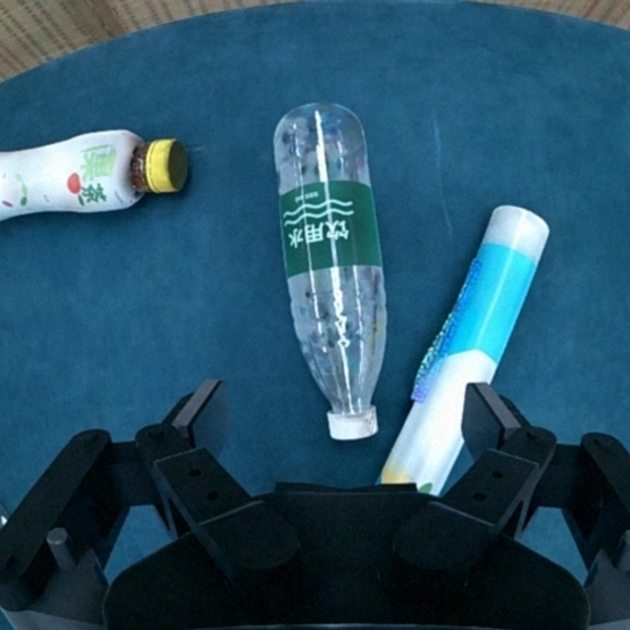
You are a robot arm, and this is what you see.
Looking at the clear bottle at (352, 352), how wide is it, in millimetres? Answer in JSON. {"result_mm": 62}
